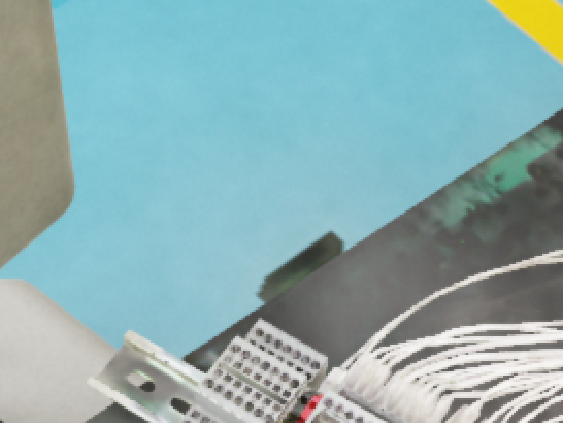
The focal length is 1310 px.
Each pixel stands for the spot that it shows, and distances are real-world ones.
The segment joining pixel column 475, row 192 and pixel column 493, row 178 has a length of 1.5 cm.
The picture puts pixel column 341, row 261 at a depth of 67.1 cm.
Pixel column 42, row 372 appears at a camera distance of 121.2 cm.
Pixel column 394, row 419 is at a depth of 57.4 cm.
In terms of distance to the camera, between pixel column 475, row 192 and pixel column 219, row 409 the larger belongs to pixel column 475, row 192.
